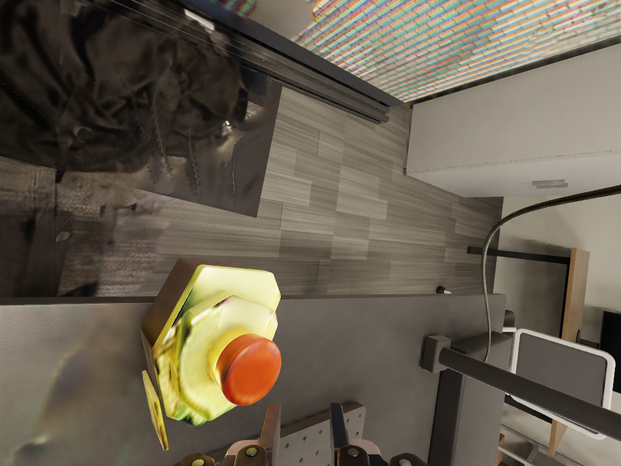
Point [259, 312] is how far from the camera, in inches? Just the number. 8.2
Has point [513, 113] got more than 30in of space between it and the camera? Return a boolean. true
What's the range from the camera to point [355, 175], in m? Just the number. 1.571
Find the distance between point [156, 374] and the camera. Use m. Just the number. 0.186
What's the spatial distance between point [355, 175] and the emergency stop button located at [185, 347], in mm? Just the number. 1485
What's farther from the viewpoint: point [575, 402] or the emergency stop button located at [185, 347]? point [575, 402]
